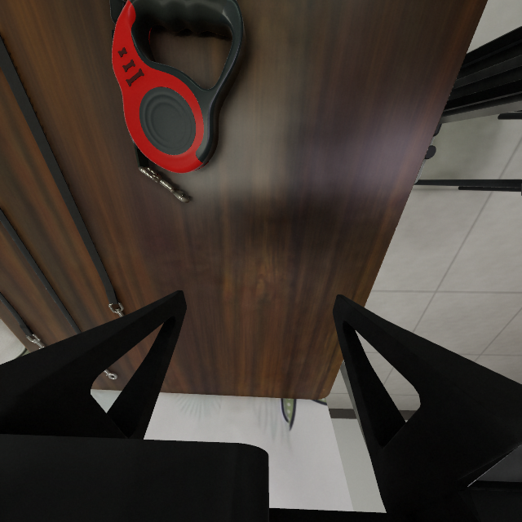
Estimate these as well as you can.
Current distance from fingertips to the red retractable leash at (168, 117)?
16.4 cm

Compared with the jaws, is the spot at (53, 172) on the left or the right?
left

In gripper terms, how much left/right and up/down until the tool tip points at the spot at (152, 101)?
left: 8.8 cm / up: 11.1 cm

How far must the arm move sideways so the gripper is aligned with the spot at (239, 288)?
left: 3.4 cm

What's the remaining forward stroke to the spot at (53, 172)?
13.5 cm

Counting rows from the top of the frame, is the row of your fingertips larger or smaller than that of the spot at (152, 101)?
larger

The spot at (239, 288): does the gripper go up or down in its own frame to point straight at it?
down

